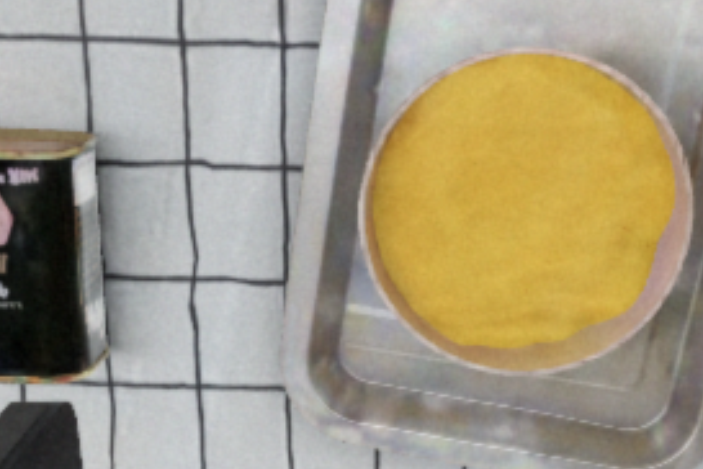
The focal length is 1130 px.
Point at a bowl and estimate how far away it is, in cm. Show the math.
Pixel: (673, 238)
Endpoints: (408, 329), (645, 92)
Size in the image = √((645 − 408)² + (329 − 92)²) = 335 px
True size ≈ 11.7 cm
Depth = focal length × true size ÷ size in the image = 1130 × 11.7 ÷ 335 = 39.5 cm
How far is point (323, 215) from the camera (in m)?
0.432
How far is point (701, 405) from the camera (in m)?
0.457
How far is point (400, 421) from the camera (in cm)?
46.5
